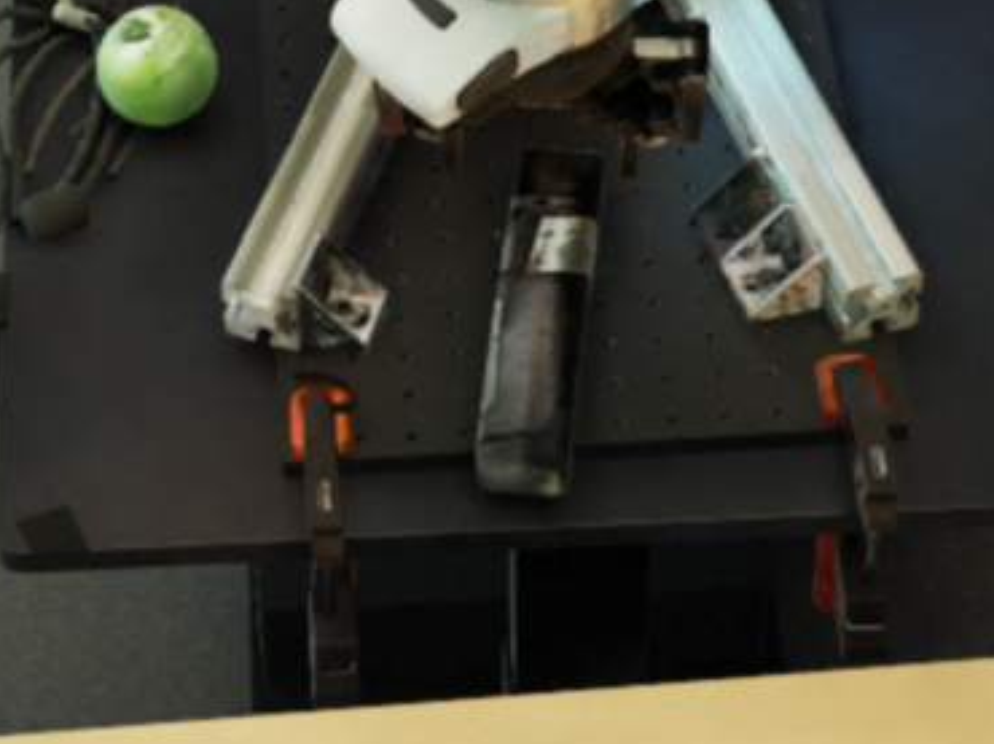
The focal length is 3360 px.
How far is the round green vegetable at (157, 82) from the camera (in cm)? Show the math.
Real size ≈ 6.4 cm
Edges: (157, 5), (157, 126)
Size in the image = 126 - 5 = 121 px
Depth = focal length × real size / size in the image = 3360 × 6.4 / 121 = 177.7 cm
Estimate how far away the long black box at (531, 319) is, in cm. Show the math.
Real size ≈ 4.4 cm
Edges: (494, 315), (585, 326)
Size in the image = √((585 - 494)² + (326 - 315)²) = 92 px
Depth = focal length × real size / size in the image = 3360 × 4.4 / 92 = 160.7 cm
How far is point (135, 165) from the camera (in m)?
1.779
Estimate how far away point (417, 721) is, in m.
1.521
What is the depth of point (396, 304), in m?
1.682
